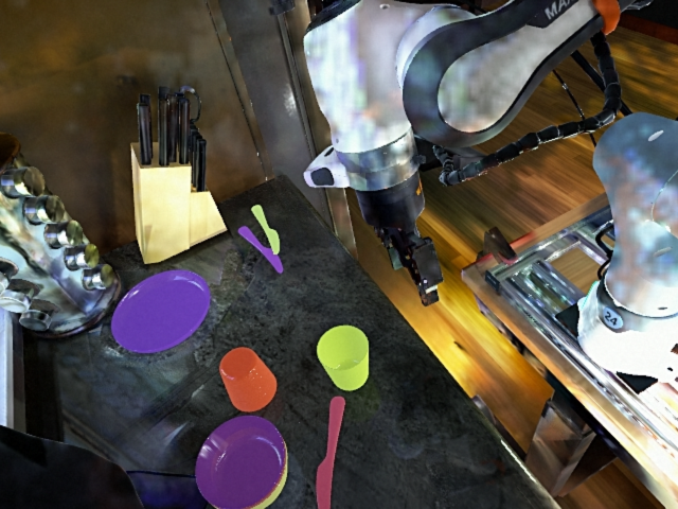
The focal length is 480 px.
Check which of the yellow-green knife at 257,210 and the knife block at 159,197 is farther from the camera. Tell me briefly.
Answer:
My answer is the yellow-green knife.
Check which of the purple plate at 170,302 and the purple bowl at 226,458 is farther from the camera. Tell me briefly.
Answer:
My answer is the purple plate.
Check which of the red knife at 333,437 and pixel 71,314 is farther from the camera. Tell me briefly.
Answer:
My answer is pixel 71,314.
Check which of pixel 322,98 and pixel 388,245 is farther from the camera. Tell me briefly.
Answer:
My answer is pixel 388,245.
Check which of pixel 426,13 and the green cup at 337,345 is farther from the camera. Tell me briefly.
Answer:
My answer is the green cup at 337,345.
Check which of pixel 166,92 and pixel 0,222 is farther from the camera. Tell me briefly.
Answer:
My answer is pixel 166,92.
Along the viewing direction, how far away is pixel 106,292? Tell me briefly.
Answer:
Looks like 95.0 centimeters.
